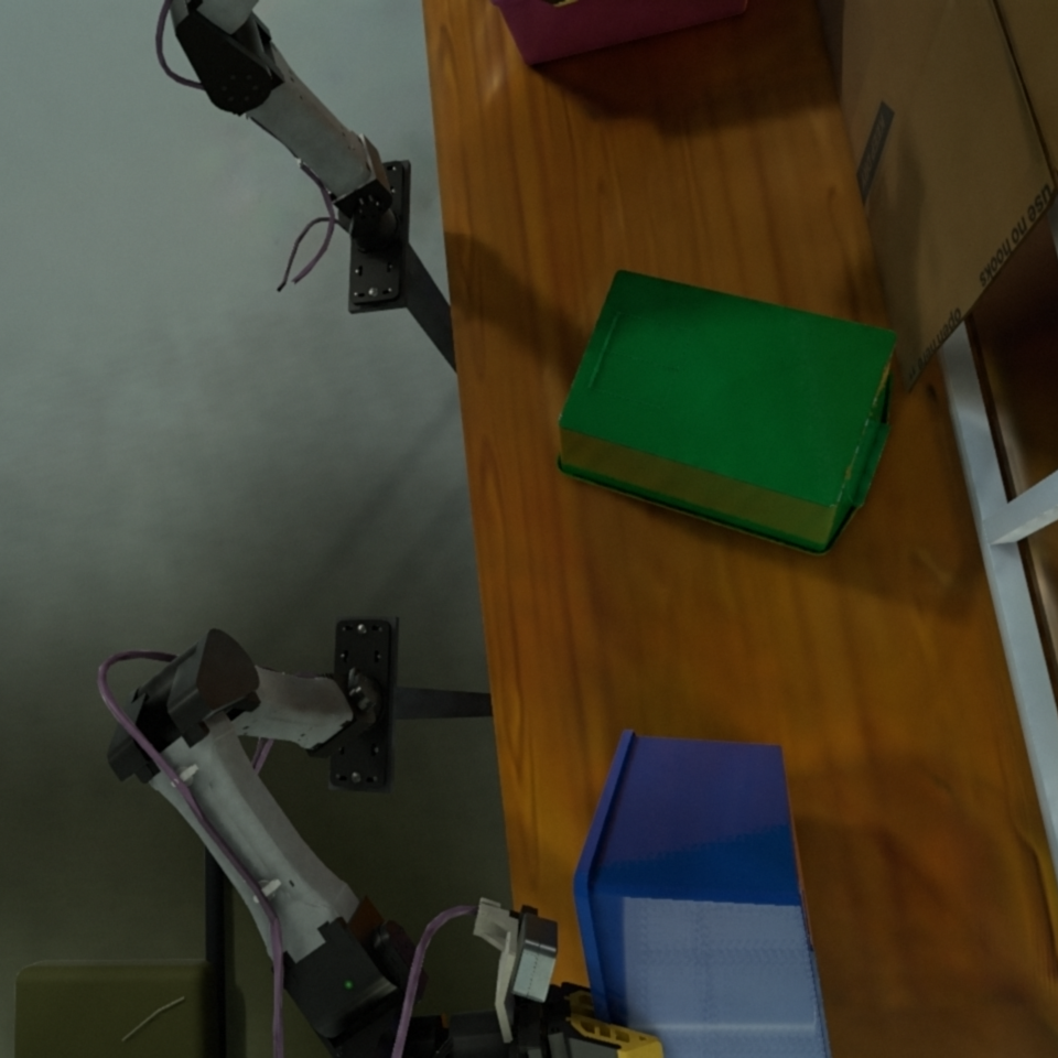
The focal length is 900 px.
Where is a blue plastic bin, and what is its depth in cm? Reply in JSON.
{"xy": [672, 840], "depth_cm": 67.0}
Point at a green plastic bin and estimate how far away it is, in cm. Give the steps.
Location: (692, 418)
Edge pixels: (583, 356), (881, 452)
Size in pixels = √((881 − 583)² + (452 − 356)²) = 313 px
Physical size ≈ 33.9 cm
Depth = focal length × physical size / size in pixels = 900 × 33.9 / 313 = 97.5 cm
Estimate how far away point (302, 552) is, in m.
2.161
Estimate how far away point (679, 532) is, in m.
1.017
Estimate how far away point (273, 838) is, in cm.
65.1
